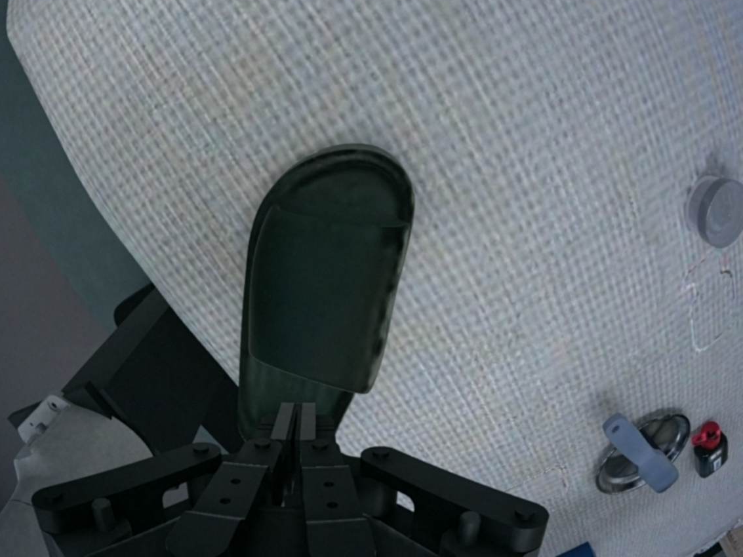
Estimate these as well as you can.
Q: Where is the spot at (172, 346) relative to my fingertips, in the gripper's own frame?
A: 19.8 centimeters left, 6.7 centimeters down and 39.2 centimeters forward
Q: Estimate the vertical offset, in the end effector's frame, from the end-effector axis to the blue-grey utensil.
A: 15.8 centimeters down
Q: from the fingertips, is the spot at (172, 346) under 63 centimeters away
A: Yes
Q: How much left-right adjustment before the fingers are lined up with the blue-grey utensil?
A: 36.7 centimeters right
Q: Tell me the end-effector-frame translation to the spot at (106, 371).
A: 25.3 centimeters left, 8.0 centimeters down and 29.7 centimeters forward
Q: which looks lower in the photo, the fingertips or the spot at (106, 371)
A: The fingertips
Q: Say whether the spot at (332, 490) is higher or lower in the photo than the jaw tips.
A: Lower
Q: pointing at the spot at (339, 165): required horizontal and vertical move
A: 2.0 centimeters right and 12.5 centimeters up
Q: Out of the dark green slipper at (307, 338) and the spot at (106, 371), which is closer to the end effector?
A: The dark green slipper
